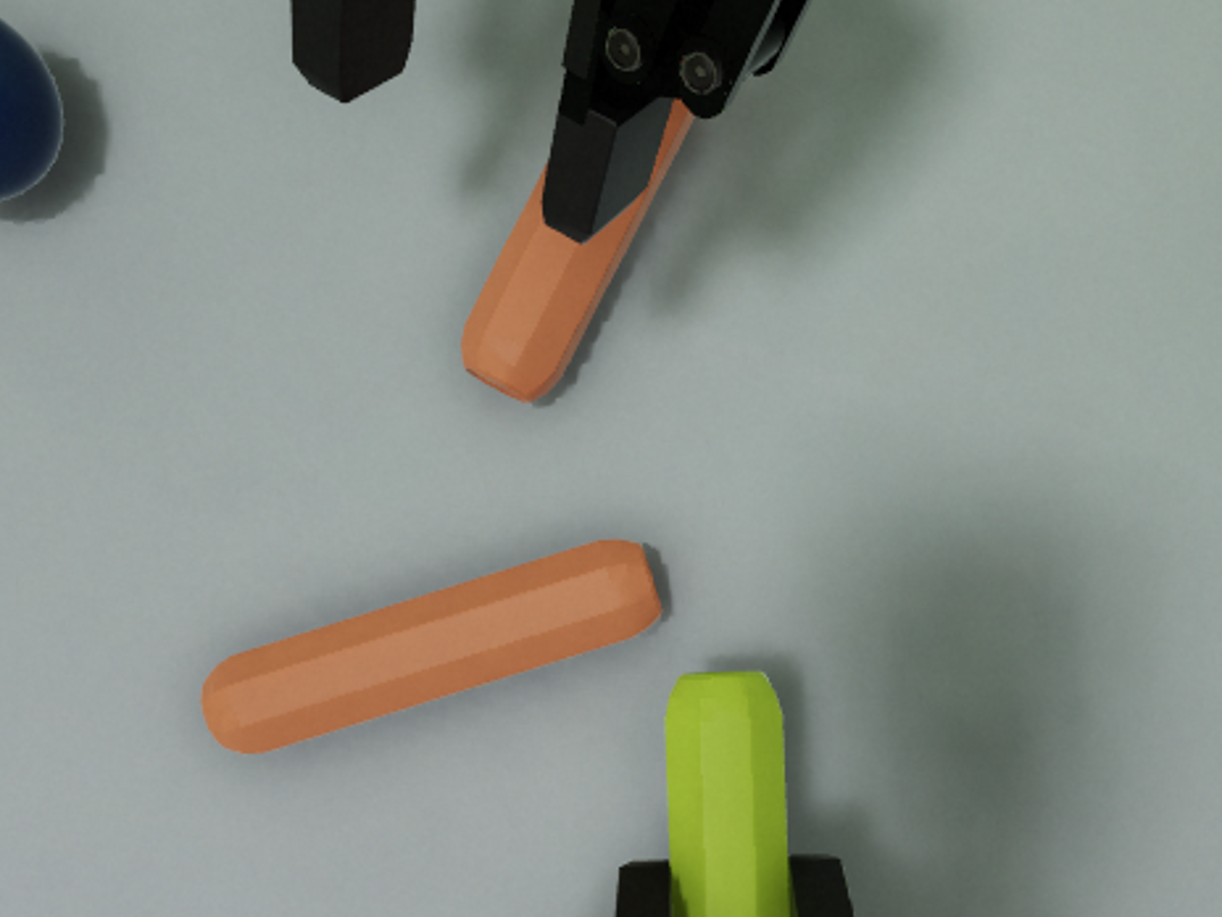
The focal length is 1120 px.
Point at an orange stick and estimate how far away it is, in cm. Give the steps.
Position in the image: (412, 633)
Endpoints: (206, 717), (652, 577)
Apparent size = √((652 − 206)² + (717 − 577)²) = 467 px
Real size ≈ 8.3 cm
Distance from the camera = focal length × real size / apparent size = 1120 × 8.3 / 467 = 19.9 cm
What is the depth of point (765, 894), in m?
0.173
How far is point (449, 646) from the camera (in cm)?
19.8
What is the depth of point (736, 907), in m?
0.171
